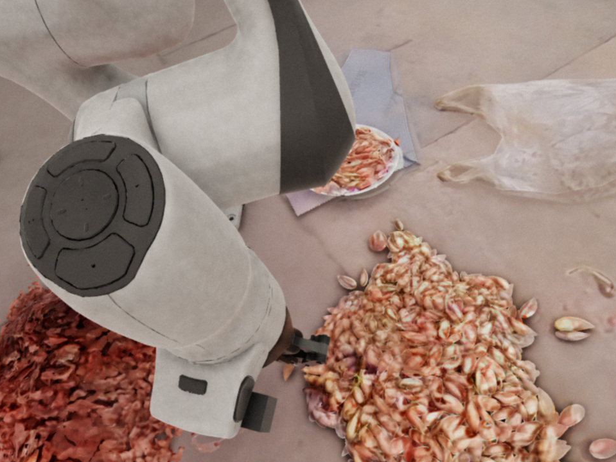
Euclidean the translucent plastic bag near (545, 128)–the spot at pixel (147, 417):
26.3 inches.
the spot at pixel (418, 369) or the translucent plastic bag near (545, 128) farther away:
The translucent plastic bag near (545, 128).
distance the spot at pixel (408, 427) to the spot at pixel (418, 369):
2.4 inches.
